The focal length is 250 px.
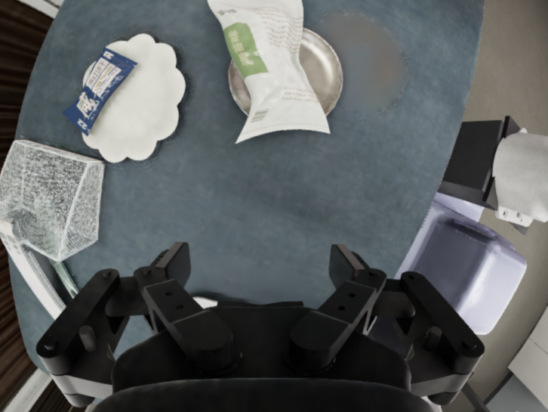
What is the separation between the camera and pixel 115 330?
82mm

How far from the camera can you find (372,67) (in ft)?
0.900

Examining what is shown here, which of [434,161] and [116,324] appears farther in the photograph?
[434,161]

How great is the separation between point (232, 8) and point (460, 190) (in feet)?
1.695

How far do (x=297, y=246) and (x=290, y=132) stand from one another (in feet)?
0.469

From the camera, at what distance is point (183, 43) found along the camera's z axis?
25.4 cm

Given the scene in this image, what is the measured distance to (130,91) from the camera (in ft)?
0.856

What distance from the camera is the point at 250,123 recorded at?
241mm

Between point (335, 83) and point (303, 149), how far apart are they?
9.1 centimetres

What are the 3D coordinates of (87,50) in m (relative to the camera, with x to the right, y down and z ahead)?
(-0.267, -0.222, 0.240)

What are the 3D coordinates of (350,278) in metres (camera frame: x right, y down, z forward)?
(0.036, 0.034, 0.112)

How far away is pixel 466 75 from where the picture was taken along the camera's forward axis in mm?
279

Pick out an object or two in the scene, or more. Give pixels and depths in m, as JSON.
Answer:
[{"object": "blue snack bag", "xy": [106, 71], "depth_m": 0.229}, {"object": "white bag", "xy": [277, 70], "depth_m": 0.217}, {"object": "long white bar", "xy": [20, 258], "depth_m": 0.219}, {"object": "white wire mesh basket", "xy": [26, 142], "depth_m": 0.249}]

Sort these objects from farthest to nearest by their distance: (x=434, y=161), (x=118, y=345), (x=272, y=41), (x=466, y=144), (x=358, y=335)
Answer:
(x=466, y=144) → (x=118, y=345) → (x=434, y=161) → (x=272, y=41) → (x=358, y=335)

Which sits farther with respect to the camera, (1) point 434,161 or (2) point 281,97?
(1) point 434,161

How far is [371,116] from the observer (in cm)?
28.9

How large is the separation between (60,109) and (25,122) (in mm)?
96

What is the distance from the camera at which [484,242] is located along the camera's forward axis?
0.349 meters
